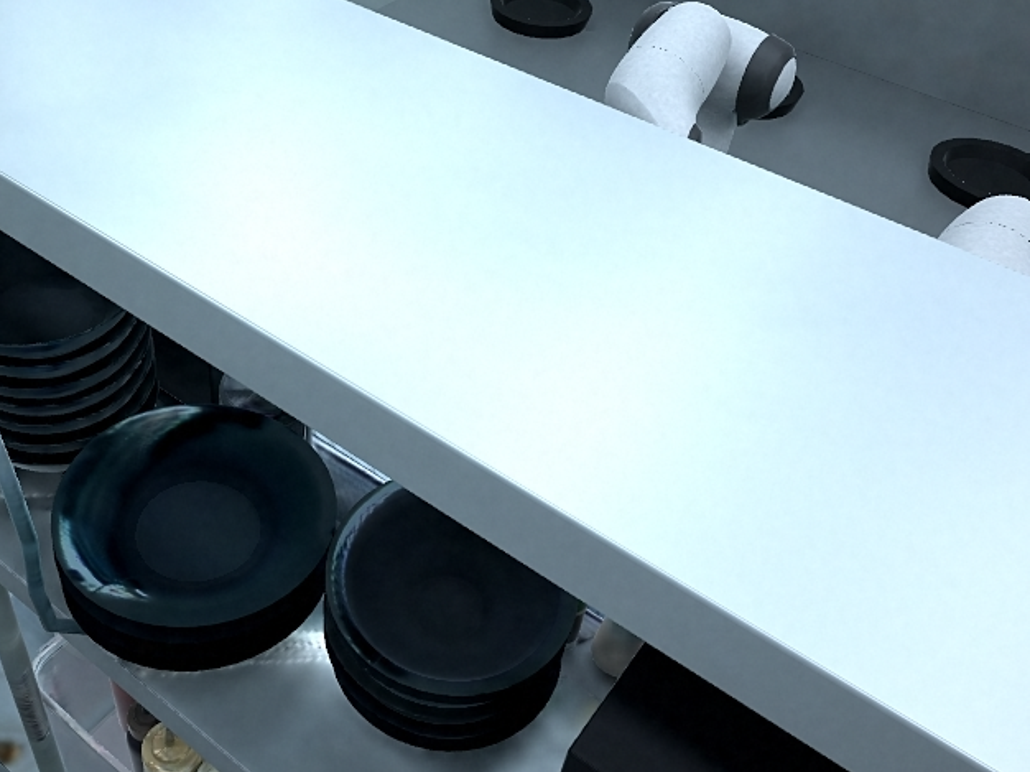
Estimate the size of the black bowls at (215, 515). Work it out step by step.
Physical size ≈ 20.8 cm
Opposite edges: (51, 515), (337, 515)
Size in pixels = 337 − 51 = 286 px
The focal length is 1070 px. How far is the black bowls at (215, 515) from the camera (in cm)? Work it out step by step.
Depth = focal length × physical size / size in pixels = 1070 × 20.8 / 286 = 77.8 cm
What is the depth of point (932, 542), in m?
0.379
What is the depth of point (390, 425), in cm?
41.7
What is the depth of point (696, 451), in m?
0.405
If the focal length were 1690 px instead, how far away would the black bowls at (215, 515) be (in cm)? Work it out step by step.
Depth = focal length × physical size / size in pixels = 1690 × 20.8 / 286 = 122.9 cm
